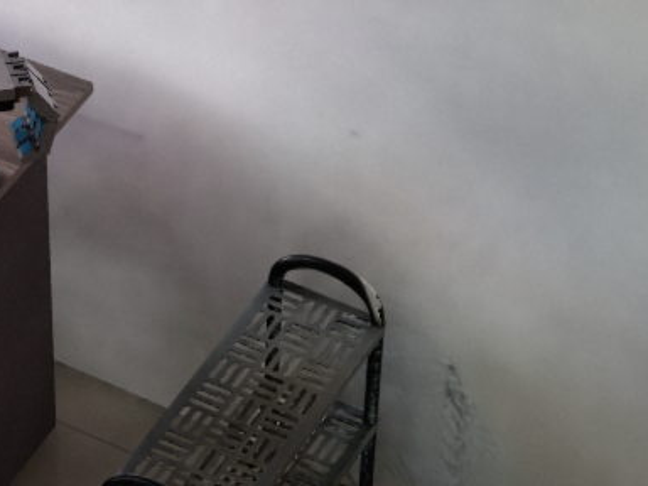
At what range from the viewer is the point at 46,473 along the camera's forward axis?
5081 mm

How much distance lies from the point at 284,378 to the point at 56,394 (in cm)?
74.5

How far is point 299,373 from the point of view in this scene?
15.080 feet

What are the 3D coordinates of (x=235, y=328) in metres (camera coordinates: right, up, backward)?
(-0.135, -0.129, -4.662)

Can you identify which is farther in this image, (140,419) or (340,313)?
(140,419)

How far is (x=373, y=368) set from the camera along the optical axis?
473.4 centimetres

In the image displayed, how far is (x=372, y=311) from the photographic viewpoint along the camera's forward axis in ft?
15.272

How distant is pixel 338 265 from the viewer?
15.253ft

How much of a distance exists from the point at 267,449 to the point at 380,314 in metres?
0.312

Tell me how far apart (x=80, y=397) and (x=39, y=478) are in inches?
7.75

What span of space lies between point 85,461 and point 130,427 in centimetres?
10.8

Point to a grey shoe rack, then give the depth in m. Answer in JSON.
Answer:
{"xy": [274, 463], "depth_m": 4.461}

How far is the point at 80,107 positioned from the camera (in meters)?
4.653

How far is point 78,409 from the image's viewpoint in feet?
17.033

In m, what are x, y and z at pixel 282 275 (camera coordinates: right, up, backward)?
(-0.063, -0.051, -4.710)

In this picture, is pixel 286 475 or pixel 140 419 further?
pixel 140 419

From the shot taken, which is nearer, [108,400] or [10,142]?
[10,142]

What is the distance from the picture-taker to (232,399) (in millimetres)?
4553
